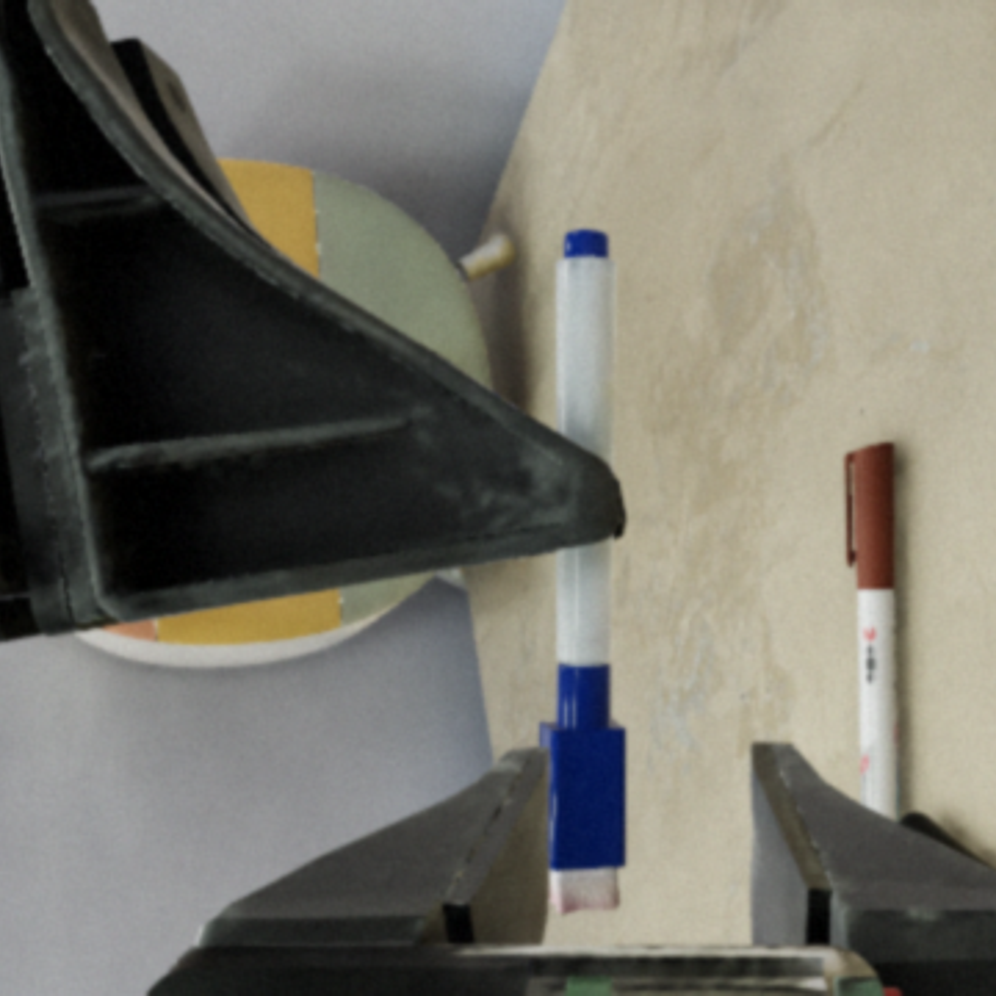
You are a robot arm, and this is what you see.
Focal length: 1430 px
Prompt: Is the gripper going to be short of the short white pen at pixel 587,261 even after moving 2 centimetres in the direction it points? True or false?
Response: True

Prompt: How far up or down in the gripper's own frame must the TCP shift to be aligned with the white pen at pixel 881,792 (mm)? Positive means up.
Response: -41

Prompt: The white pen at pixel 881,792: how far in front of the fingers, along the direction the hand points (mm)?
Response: 194

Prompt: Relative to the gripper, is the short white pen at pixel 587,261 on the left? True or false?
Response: True

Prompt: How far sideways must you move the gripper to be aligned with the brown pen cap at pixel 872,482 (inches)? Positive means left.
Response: -2.4

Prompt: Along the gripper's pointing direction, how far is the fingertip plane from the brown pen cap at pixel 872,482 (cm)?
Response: 20.3

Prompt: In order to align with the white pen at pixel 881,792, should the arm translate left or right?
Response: right

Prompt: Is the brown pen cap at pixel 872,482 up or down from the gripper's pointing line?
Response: up

